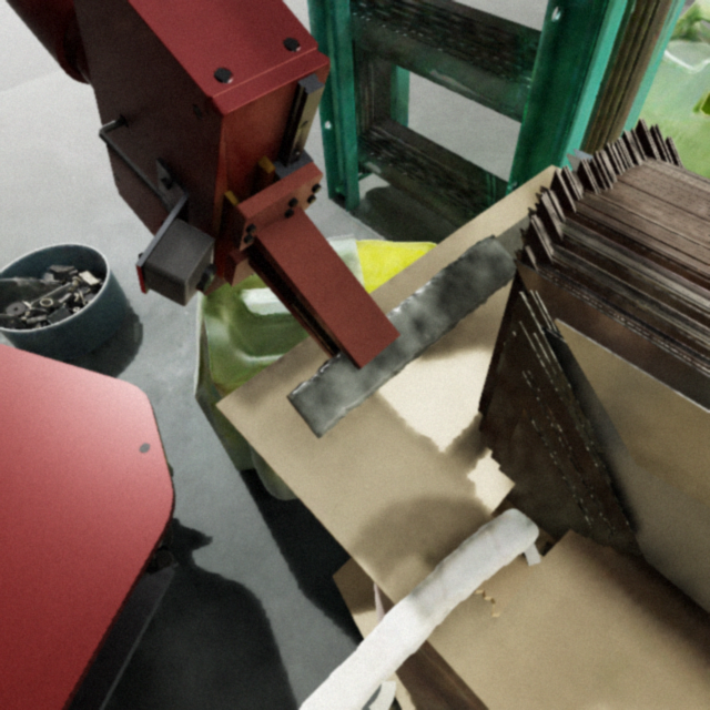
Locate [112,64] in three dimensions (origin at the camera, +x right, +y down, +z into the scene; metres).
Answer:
(-0.083, -0.099, 0.173)

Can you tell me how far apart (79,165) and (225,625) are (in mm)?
1307

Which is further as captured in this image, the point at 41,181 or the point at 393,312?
the point at 41,181

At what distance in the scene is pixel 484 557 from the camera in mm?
177

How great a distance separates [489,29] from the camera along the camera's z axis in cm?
76.4

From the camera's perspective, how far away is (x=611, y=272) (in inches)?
6.01

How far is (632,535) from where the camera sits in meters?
0.185

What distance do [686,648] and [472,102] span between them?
1.617m

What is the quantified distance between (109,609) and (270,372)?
39.8cm

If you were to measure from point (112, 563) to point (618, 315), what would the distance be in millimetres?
552

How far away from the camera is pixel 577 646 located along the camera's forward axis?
0.181m

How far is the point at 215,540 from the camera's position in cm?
77.5

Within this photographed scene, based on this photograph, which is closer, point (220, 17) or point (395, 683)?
point (220, 17)

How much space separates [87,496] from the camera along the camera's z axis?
572 millimetres

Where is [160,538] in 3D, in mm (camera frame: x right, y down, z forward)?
(-210, 198, 544)

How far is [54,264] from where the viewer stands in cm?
108.9

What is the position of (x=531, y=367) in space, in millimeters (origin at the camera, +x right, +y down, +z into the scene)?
(60, 4, 171)

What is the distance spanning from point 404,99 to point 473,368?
1056mm

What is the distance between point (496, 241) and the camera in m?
0.247

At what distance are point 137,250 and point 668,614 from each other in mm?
1238

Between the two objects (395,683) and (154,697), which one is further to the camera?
(154,697)

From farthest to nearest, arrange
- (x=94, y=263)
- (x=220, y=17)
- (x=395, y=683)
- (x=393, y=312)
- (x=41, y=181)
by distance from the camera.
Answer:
1. (x=41, y=181)
2. (x=94, y=263)
3. (x=395, y=683)
4. (x=393, y=312)
5. (x=220, y=17)

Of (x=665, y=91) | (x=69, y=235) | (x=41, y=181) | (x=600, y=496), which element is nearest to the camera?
(x=600, y=496)
